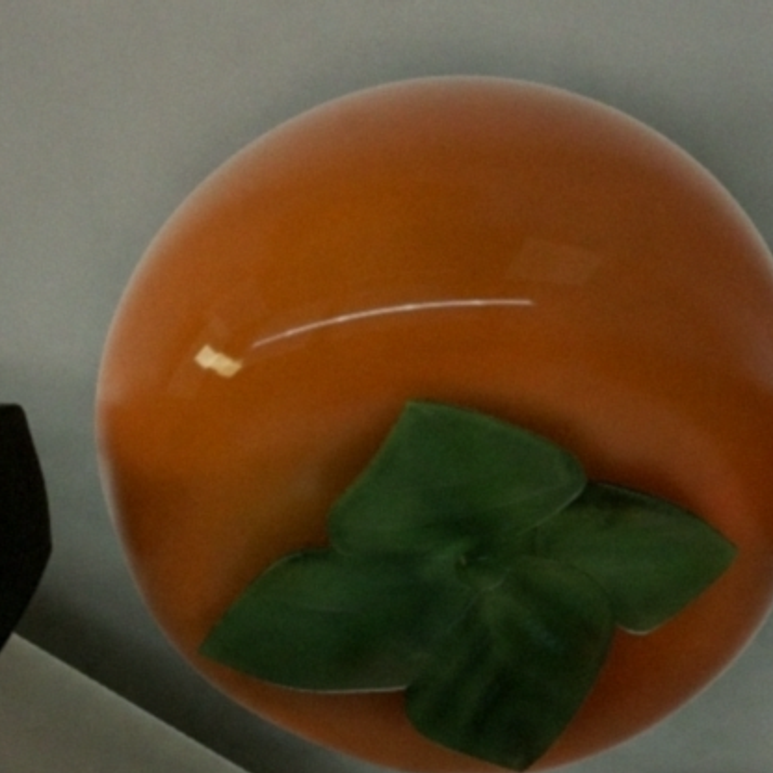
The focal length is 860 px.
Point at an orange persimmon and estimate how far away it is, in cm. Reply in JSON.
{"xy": [439, 407], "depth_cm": 6.8}
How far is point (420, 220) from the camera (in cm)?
6.7
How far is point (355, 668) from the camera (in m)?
0.091
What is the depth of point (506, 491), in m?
0.079
